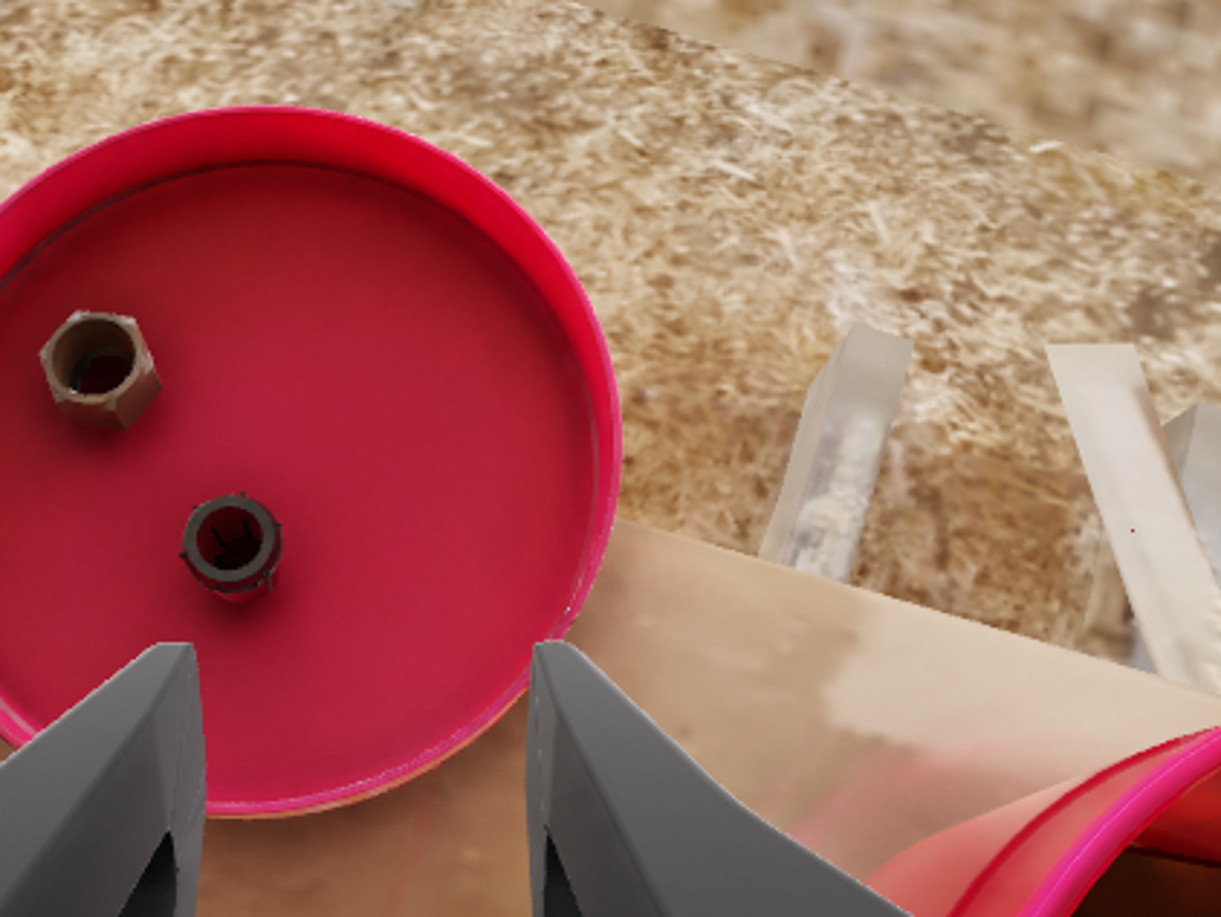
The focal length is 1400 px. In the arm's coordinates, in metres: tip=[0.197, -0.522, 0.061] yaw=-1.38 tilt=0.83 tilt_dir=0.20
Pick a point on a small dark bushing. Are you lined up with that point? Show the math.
Small dark bushing: pixel (209, 533)
Spot straight below the gripper: (396, 815)
Gap right in the picture ≈ -0.029 m
Gap up in the picture ≈ 0.043 m
Picture right, in the arm's axes = (cos(yaw), sin(yaw)) = (cos(-1.38), sin(-1.38)) = (0.190, -0.982)
Picture up, in the arm's axes = (-sin(yaw), cos(yaw)) = (0.982, 0.190)
Move = gap right × picture right + gap up × picture up = -0.029 × (0.190, -0.982) + 0.043 × (0.982, 0.190) = (0.037, 0.037) m
Target = tip + move = (0.197, -0.522) + (0.037, 0.037) = (0.234, -0.485) m
Distance to move = √(0.037² + 0.037²) = 0.052 m
Lined up (within 0.02 m)? 0.052 ≥ 0.02, so no
